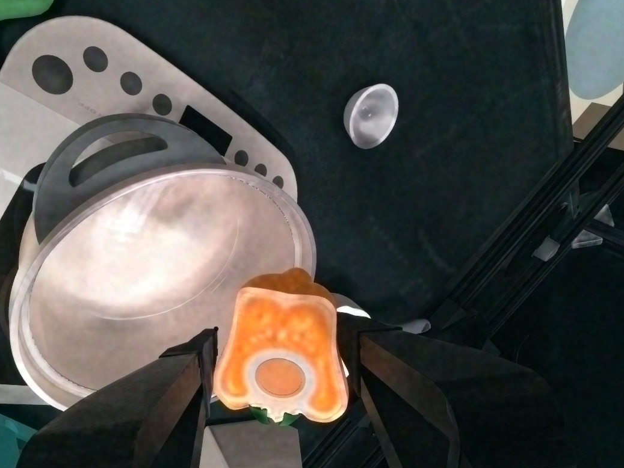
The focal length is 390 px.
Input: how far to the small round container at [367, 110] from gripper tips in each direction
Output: right by 7.4 centimeters / up by 6.9 centimeters / forward by 14.1 centimeters
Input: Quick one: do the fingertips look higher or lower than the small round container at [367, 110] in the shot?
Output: lower
